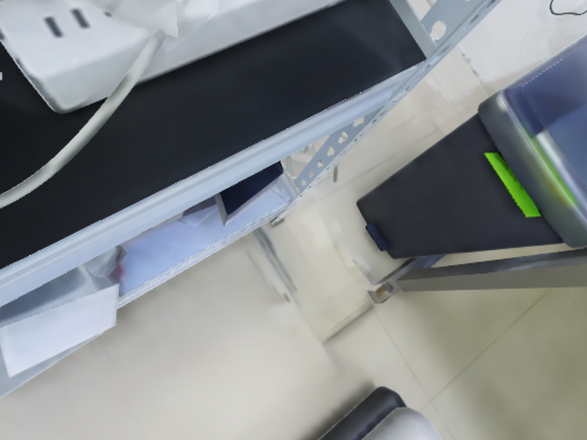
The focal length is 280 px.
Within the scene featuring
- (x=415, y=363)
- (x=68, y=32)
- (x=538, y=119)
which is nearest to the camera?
(x=68, y=32)

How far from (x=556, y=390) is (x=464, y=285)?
0.610 meters

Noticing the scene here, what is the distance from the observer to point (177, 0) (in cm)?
14.4

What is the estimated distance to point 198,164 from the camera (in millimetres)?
181

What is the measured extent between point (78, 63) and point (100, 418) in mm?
643

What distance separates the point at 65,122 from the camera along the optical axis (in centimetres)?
16.1

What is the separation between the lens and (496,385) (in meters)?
0.783

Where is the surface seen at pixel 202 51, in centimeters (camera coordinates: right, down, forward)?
(-6.3, -10.7, 19.4)

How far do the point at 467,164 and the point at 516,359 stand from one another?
679 mm

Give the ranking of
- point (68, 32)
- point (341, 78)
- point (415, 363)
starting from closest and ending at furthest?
1. point (68, 32)
2. point (341, 78)
3. point (415, 363)

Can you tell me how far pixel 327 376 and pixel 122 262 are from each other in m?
0.521

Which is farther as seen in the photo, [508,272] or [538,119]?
[508,272]

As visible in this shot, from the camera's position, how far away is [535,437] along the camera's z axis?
778mm

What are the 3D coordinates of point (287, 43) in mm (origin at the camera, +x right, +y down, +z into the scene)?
(-9, -126, 229)

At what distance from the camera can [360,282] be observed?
0.737 m

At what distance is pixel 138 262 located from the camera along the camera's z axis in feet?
1.424

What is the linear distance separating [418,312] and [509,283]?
307 mm

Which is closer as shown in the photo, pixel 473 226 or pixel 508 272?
pixel 508 272

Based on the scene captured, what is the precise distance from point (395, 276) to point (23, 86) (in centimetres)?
74.8

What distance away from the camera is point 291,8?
21.9cm

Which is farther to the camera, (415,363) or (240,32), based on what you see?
(415,363)

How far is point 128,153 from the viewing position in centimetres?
16.9

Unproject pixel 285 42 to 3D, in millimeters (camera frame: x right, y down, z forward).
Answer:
(-10, -127, 229)
